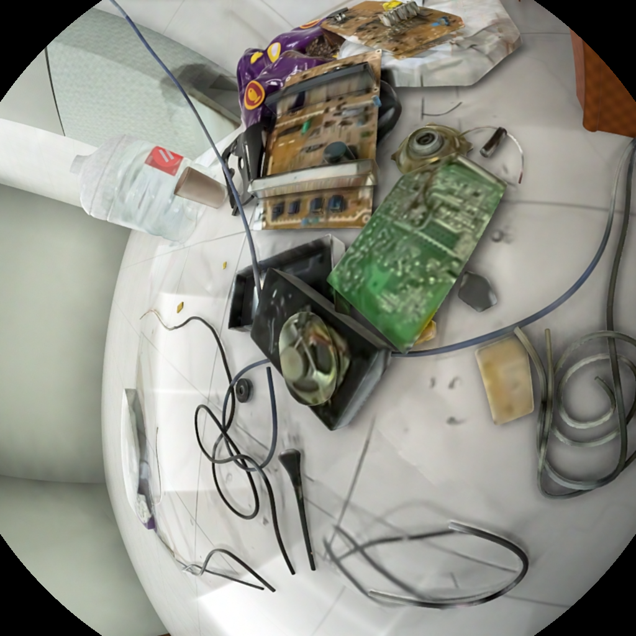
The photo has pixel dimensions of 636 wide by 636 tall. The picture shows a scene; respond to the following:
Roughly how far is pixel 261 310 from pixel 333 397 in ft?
0.485

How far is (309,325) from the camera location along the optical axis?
23.7cm

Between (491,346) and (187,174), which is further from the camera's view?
(187,174)

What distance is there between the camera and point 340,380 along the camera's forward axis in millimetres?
234

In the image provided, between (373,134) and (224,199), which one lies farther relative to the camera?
(224,199)

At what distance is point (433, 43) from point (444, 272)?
356 mm

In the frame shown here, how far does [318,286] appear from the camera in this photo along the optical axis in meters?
0.310

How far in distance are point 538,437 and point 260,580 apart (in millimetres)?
448

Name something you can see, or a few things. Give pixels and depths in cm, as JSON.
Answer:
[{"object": "large clear water bottle", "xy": [114, 184], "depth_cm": 47.0}, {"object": "tan block", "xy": [496, 358], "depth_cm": 17.1}, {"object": "black speaker box", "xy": [315, 359], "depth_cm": 22.5}, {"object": "brown circuit board", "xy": [408, 31], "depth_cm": 20.1}, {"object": "green circuit board", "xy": [458, 200], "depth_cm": 19.7}]

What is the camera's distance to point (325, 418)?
0.244 meters

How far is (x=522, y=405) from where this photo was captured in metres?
0.149

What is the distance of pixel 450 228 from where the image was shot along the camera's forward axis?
0.654 feet

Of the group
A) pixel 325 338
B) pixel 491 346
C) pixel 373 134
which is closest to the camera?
pixel 491 346

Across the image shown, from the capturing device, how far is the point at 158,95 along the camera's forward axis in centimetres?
50.9

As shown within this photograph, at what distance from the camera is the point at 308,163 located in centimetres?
32.0

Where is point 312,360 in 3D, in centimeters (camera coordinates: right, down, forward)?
(-0.5, 3.7, 22.6)

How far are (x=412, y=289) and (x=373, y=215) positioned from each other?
9.0 cm

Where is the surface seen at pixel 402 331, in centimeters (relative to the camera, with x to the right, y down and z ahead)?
(7.0, 1.1, 21.0)
